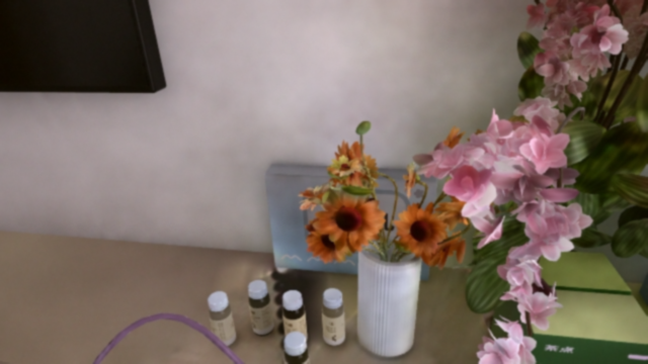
Operator: Find which of the small bottle at pixel (291, 351) and the point at (299, 85) lies farther from the camera.
A) the small bottle at pixel (291, 351)
B) the point at (299, 85)
Robot: B) the point at (299, 85)
Operator: Give an estimate of the distance between the point at (494, 267) and the small bottle at pixel (291, 351).
A) 156 mm
B) 314 mm
C) 1284 mm
D) 635 mm
Robot: B) 314 mm
Operator: What's the depth of the point at (439, 339) in this frame?
A) 391 mm
B) 733 mm
Robot: B) 733 mm
Operator: how far away is the point at (494, 267) from the camera in this shot
A) 284 mm
B) 542 mm
C) 78 mm
D) 148 mm
Robot: B) 542 mm
Operator: Please tell me the depth of the point at (300, 90) as seen from the camera.
A) 476 mm
B) 790 mm
Robot: B) 790 mm
Operator: How far is it from the point at (563, 282) over to the point at (637, 146)?
A) 205 mm
B) 56 mm
C) 108 mm
D) 392 mm
Robot: A) 205 mm
Operator: Check if the point at (563, 282) is closer to camera than the point at (643, 116).
A) No
B) Yes
Robot: A) No
Operator: How far off is the point at (637, 146) from whoever took this picture?
A) 331 mm
B) 501 mm
C) 219 mm
D) 144 mm
Robot: B) 501 mm
